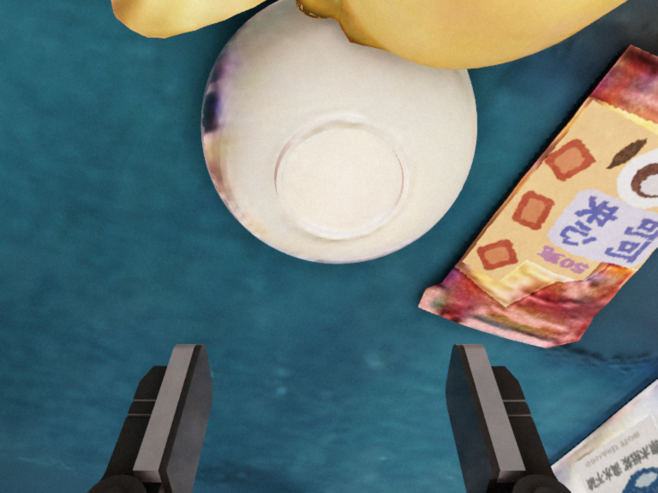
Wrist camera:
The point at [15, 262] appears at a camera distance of 289 mm.
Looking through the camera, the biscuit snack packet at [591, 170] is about 246 mm away.
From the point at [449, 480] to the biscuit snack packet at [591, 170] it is 274 mm.
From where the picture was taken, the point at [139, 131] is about 248 mm away.
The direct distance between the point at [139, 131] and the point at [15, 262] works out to 108 mm.
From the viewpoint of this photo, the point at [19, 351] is 328 mm away.
